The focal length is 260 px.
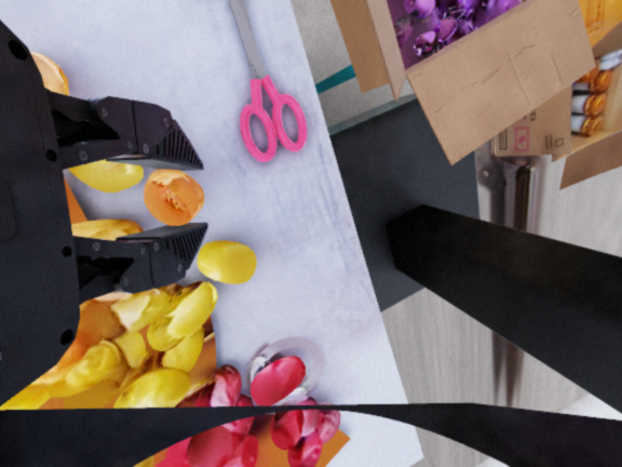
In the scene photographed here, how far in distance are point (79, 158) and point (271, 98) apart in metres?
0.17

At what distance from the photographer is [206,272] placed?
0.22 m

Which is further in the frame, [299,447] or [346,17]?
[346,17]

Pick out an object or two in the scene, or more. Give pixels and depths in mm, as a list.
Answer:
- pink handled scissors [248, 44]: 205 mm

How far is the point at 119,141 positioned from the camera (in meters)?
0.10

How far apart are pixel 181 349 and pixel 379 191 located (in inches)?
26.30

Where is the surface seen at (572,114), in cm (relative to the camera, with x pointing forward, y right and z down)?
(111.8, 100.6, -46.5)

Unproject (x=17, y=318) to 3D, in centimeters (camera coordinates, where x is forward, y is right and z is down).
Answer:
(5.2, -6.4, 1.8)

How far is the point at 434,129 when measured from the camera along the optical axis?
0.46 metres

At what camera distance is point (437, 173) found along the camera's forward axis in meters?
0.84

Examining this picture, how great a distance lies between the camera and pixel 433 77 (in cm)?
44.7

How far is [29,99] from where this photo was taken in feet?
0.18

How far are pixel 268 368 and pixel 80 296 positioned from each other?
25.3 centimetres

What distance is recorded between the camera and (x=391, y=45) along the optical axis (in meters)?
0.37

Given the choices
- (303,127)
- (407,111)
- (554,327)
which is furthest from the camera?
(407,111)

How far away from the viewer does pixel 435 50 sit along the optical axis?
0.52 metres

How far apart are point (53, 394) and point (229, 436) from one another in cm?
16.5

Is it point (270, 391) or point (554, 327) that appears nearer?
point (270, 391)
